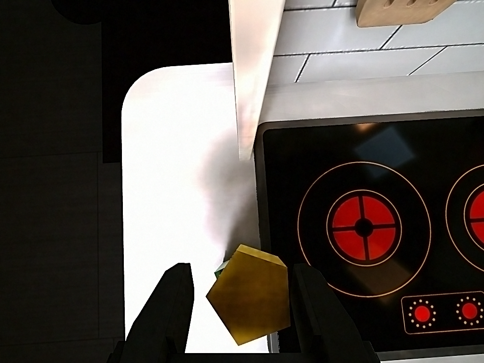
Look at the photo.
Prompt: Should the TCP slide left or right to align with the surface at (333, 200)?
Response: My answer: right.

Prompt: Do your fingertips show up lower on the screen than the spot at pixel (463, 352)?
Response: No.

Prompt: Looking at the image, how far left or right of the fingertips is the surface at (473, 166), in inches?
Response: It comes to 7.5 inches right.

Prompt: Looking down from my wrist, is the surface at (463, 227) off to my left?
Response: No.

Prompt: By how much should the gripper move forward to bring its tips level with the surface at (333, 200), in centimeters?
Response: That'd be 7.3 centimeters.

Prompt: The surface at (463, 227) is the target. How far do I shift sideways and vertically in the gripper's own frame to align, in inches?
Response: Go 7.0 inches right and 0.7 inches down.

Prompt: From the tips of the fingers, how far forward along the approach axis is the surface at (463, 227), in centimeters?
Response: About 6.1 centimeters along the axis.

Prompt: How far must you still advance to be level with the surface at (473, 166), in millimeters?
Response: Roughly 89 millimeters.

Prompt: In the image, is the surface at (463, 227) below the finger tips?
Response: No.

